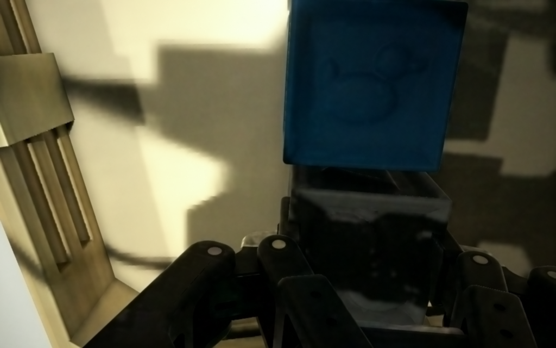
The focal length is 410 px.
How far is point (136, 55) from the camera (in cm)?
18.2
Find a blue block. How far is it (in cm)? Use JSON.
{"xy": [348, 105], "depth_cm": 13.5}
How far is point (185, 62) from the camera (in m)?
0.18
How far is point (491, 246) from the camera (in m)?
0.21
